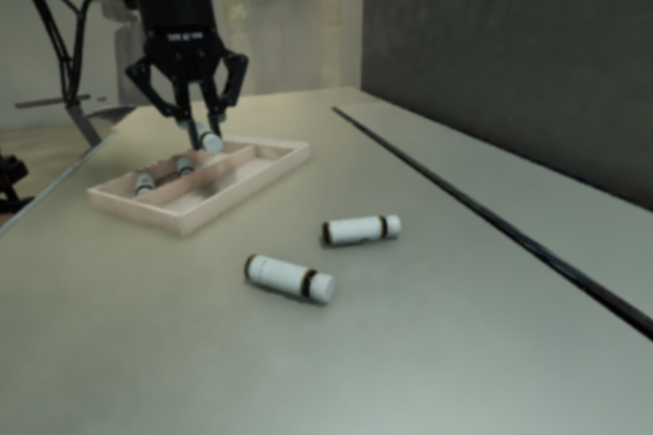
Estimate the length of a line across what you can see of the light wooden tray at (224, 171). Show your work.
True span ≈ 29.8 cm
Opposite edges: (125, 216), (309, 144)
Span in pixels = √((309 - 125)² + (216 - 144)²) = 198 px
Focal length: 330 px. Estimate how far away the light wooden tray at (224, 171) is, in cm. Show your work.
Distance = focal length × true span / span in pixels = 330 × 29.8 / 198 = 49.7 cm
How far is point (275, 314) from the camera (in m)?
0.264
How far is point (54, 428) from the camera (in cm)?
19.6
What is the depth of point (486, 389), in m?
0.200
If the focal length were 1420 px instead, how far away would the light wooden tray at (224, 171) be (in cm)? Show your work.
Distance = focal length × true span / span in pixels = 1420 × 29.8 / 198 = 213.7 cm
